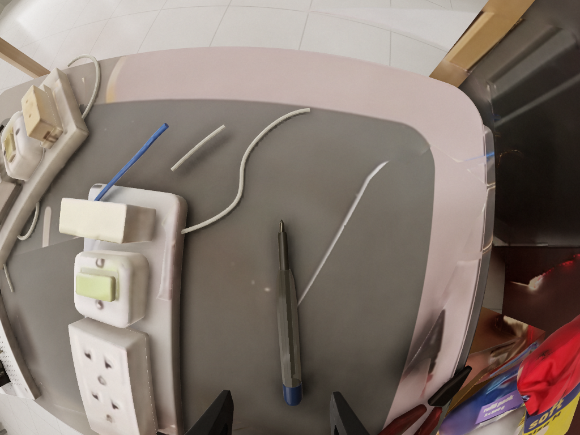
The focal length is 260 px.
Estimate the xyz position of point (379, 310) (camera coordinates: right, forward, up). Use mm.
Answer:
(58, 155, -61)

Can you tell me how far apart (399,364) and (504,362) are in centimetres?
33.7

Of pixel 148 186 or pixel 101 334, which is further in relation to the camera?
pixel 148 186

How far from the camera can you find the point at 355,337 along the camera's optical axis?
155 mm

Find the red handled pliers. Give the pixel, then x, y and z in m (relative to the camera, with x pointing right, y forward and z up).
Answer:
(442, 400), at (0.119, 0.144, -0.143)

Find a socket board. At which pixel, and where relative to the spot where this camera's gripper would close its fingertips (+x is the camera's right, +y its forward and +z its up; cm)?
[50, 137], offset (-18.2, 3.9, 14.3)

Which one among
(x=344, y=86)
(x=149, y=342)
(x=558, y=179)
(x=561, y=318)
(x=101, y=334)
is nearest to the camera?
(x=101, y=334)

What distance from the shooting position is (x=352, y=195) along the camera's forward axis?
159 millimetres

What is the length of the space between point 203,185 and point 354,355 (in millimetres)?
150

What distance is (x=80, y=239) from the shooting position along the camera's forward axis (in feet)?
0.52

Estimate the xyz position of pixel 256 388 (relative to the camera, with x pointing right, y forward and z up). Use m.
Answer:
(-0.023, 0.153, -0.119)

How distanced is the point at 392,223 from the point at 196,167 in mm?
131

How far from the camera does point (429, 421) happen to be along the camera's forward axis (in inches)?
5.69

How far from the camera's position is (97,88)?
160mm

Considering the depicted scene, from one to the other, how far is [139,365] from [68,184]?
0.501ft

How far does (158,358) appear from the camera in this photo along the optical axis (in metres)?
0.14

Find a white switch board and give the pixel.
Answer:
[141, 351]

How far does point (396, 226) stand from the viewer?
0.517 feet

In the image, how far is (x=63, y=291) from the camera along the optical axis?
15.6 centimetres

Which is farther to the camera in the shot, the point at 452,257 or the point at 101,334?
the point at 452,257
